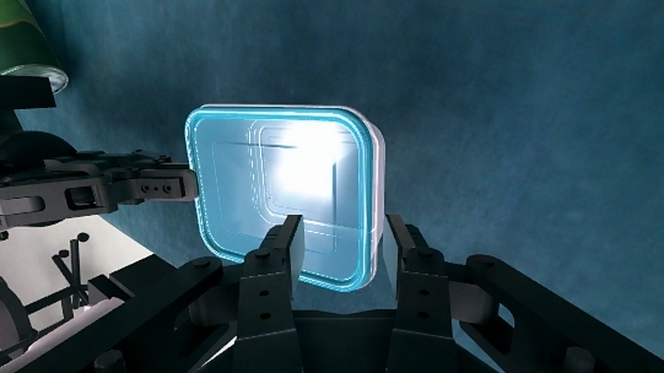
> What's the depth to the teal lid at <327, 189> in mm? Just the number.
196
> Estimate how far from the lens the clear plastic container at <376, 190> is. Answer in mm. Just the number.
186
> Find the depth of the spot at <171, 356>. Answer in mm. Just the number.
90
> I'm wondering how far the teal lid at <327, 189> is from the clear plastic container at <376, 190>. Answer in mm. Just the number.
29
